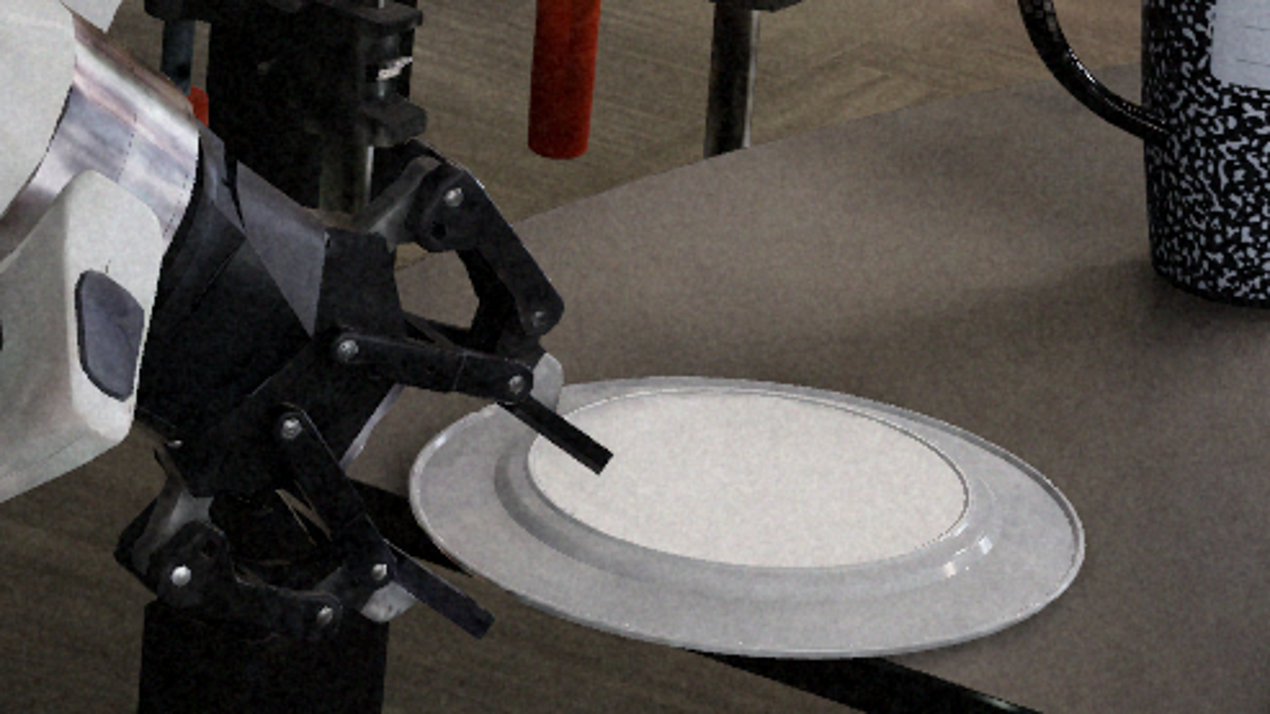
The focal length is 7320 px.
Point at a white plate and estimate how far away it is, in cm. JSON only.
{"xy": [797, 470], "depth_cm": 205.8}
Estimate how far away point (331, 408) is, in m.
1.929
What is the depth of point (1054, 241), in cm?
228.7
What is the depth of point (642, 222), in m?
2.267
